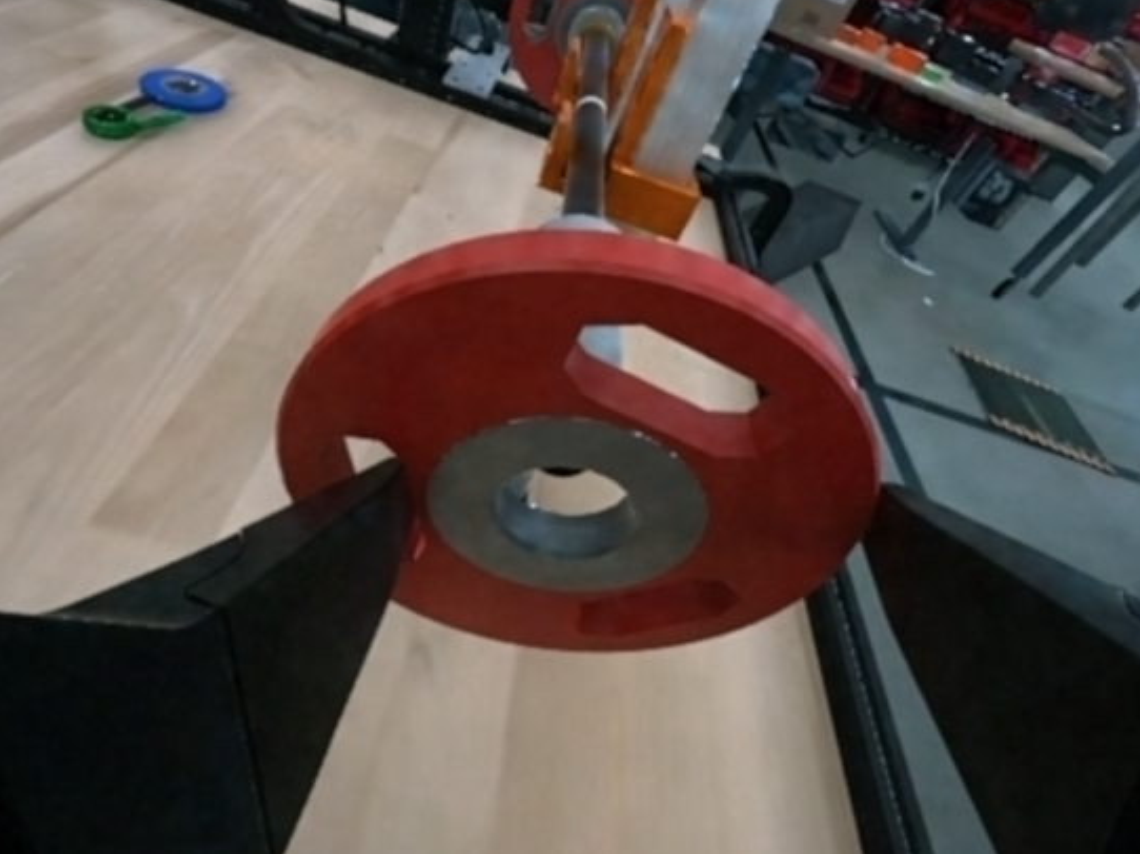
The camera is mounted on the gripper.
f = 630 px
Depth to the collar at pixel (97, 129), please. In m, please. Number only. 0.449
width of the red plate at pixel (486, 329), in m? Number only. 0.088
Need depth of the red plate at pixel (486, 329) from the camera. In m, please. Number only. 0.081
